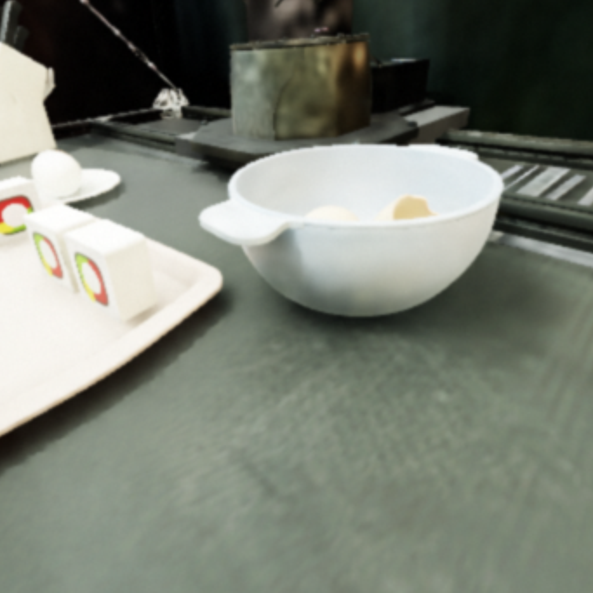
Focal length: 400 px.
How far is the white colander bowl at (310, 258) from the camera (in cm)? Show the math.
Actual size ≈ 10.7 cm
Opposite edges: (206, 230), (490, 230)
Apparent size = 490 - 206 = 284 px
Depth = focal length · actual size / apparent size = 400 · 10.7 / 284 = 15.1 cm
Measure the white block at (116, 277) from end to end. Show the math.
Actual size ≈ 5.1 cm
Opposite edges: (99, 220), (129, 319)
Apparent size = √((129 - 99)² + (319 - 220)²) = 103 px
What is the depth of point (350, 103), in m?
0.339
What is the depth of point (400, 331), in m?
0.170
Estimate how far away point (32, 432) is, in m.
0.137
